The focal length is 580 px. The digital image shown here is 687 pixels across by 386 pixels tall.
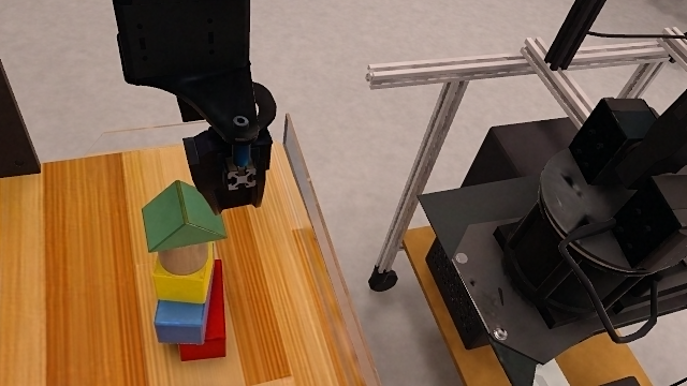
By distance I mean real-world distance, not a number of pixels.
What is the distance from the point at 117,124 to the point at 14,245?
85.4 centimetres

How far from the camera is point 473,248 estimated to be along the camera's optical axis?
0.45m

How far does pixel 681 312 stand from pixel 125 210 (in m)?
1.11

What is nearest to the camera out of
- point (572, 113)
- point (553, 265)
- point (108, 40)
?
point (553, 265)

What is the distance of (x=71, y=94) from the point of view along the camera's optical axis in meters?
1.25

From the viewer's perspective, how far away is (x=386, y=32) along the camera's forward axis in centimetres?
157.7

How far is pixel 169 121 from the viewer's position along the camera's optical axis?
1.25m

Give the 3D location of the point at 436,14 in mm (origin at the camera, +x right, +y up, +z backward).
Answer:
(270, 519, -1671)

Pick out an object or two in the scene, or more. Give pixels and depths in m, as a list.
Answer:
- yellow block (186, 291): 0.337 m
- blue block (177, 317): 0.343 m
- green wedge block (180, 201): 0.297 m
- cylinder (189, 262): 0.317 m

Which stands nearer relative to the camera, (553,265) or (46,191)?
(553,265)

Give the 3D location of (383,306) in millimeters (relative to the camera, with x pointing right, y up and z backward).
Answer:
(73, -206, -1048)

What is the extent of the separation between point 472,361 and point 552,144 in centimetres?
33.5

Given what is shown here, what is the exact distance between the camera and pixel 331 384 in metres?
0.39

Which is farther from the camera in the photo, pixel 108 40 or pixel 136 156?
pixel 108 40

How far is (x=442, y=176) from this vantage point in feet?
4.18

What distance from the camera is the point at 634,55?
73.1cm

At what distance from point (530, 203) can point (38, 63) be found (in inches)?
47.40

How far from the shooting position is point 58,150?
1.15 m
